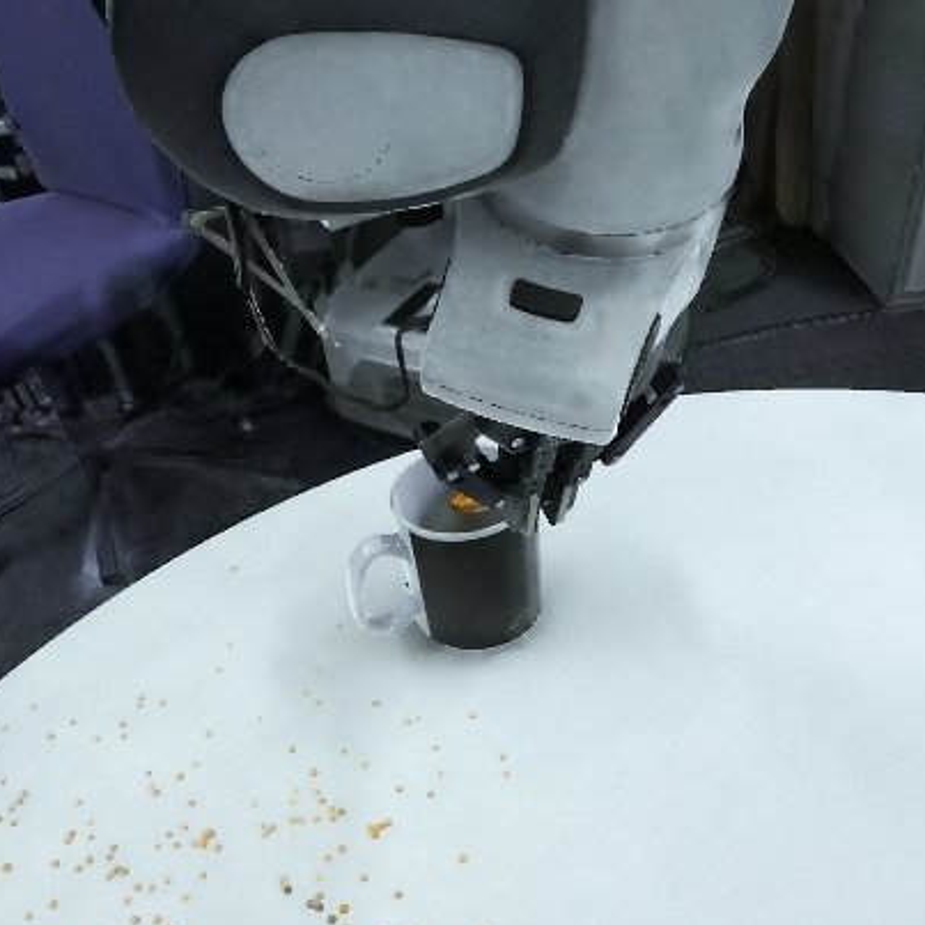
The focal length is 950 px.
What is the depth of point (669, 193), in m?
0.273
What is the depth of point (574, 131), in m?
0.252
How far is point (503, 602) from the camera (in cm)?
57.7
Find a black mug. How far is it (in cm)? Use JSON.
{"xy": [464, 586], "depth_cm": 56.2}
